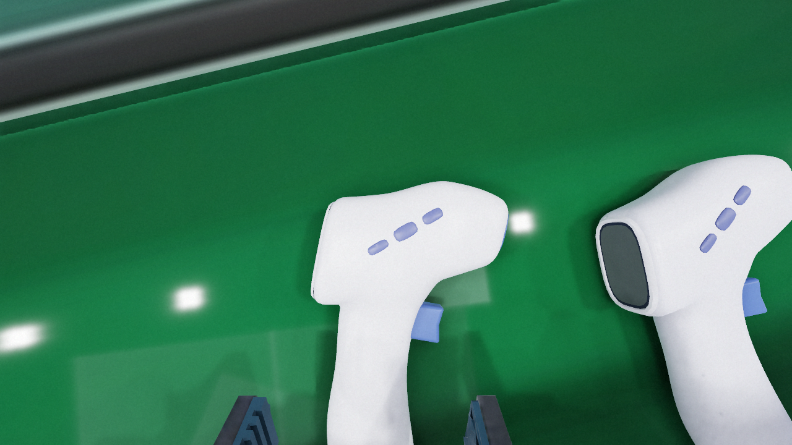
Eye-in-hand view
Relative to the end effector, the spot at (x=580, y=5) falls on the right.
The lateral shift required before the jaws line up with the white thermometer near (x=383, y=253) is 4 mm right.
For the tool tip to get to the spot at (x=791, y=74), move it 237 mm right, 103 mm up and 134 mm forward.
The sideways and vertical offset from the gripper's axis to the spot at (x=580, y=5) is 117 mm right and 139 mm up.
